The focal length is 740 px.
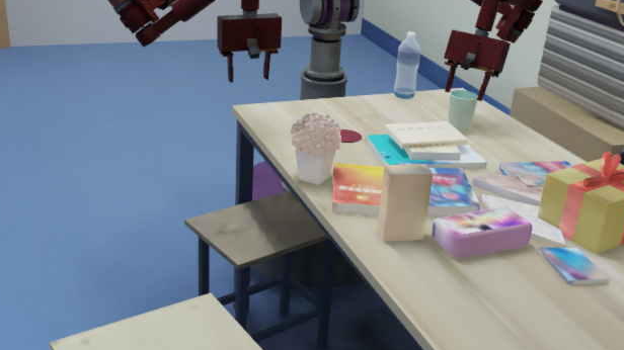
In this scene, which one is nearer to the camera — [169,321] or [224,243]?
[169,321]

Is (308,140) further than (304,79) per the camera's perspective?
No

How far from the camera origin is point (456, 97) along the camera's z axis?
2061 millimetres

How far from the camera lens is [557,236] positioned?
1573 mm

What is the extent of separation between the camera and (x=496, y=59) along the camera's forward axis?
2.007m

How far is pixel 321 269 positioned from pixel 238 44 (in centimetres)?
92.2

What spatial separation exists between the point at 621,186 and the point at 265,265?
132.0 cm

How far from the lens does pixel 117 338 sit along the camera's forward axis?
5.337 feet

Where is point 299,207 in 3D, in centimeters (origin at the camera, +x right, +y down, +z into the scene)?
(-3.8, 9.9, 223.7)

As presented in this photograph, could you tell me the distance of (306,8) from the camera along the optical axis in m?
2.378

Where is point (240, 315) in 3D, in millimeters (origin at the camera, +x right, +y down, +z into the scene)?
(-197, 386, 2044)

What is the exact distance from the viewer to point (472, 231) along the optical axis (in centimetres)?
147.9

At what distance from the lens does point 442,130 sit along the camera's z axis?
1957 millimetres

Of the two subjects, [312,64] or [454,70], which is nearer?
[454,70]

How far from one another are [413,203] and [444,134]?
0.488 m

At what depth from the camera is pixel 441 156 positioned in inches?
73.70

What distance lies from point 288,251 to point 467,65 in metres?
0.704
